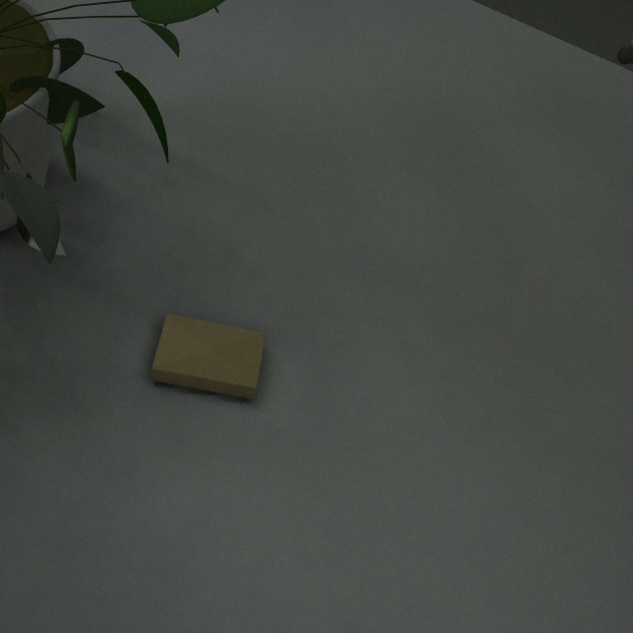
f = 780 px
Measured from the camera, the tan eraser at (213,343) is 22.6 inches away.
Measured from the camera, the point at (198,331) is 22.7 inches away.
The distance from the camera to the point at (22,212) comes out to 16.9 inches.
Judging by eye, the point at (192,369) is 21.9 inches from the camera.
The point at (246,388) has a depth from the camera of 22.0 inches.
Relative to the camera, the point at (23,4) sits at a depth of 23.2 inches.
